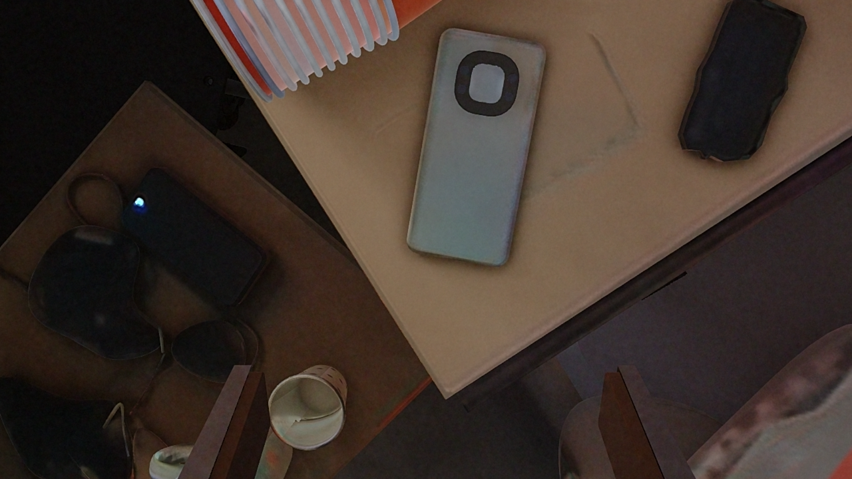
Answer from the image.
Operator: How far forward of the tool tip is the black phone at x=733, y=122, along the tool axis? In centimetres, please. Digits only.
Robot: 33.9
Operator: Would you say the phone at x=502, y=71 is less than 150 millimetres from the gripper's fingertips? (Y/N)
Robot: N
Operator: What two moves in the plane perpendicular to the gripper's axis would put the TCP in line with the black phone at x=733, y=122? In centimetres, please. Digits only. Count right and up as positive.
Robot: [20.9, -3.7]
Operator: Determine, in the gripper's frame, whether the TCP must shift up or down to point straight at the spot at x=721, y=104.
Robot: down
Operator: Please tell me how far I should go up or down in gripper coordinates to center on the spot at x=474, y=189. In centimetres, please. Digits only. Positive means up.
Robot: -8.5
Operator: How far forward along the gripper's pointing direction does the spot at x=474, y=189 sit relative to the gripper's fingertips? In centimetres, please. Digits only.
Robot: 33.6
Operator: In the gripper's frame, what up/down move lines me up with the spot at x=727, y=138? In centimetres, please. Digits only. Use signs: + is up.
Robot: -4.8
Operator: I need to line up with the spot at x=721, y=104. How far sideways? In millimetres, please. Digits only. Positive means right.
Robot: 201
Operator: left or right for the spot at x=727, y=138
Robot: right
